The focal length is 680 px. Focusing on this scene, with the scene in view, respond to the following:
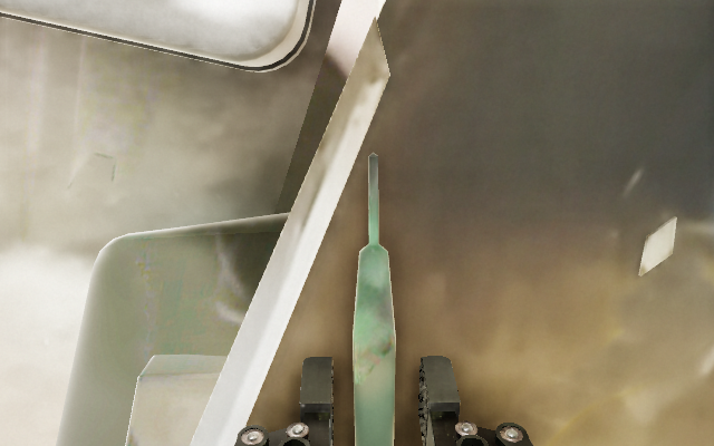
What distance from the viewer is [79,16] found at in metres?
0.613

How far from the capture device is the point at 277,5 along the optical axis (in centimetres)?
61.3

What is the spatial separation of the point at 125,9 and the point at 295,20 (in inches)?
6.05

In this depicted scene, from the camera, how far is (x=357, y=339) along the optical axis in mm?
171

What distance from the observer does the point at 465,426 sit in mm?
156

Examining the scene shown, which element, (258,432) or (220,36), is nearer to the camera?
(258,432)

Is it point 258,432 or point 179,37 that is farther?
point 179,37

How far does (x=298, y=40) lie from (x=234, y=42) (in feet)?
0.565

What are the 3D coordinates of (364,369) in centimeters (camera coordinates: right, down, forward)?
(0.2, 3.7, 17.1)

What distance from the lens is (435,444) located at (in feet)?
0.510

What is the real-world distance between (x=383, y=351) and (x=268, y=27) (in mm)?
502

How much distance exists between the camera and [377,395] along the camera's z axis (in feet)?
0.565

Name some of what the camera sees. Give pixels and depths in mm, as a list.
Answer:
- small white scrap (655, 249): 175 mm
- green screwdriver (370, 309): 168 mm

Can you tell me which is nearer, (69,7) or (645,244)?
(645,244)

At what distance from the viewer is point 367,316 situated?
0.168 m

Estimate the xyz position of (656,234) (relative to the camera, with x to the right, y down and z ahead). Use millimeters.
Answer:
(77, 3, 174)

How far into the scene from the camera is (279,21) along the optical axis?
621mm

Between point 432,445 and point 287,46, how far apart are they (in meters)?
0.605
